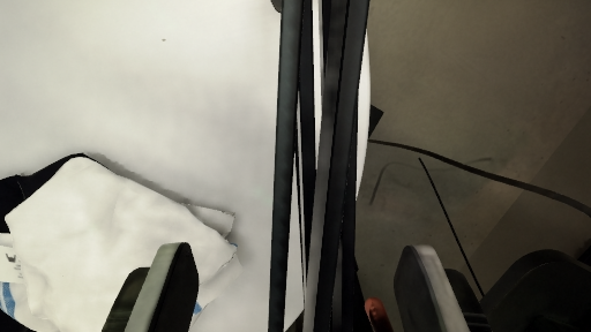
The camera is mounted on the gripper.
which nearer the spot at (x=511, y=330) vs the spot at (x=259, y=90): the spot at (x=511, y=330)
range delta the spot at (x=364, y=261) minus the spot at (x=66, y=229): 92.8 centimeters
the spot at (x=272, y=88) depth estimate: 31.1 centimeters
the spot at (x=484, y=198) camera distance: 112.9 centimeters
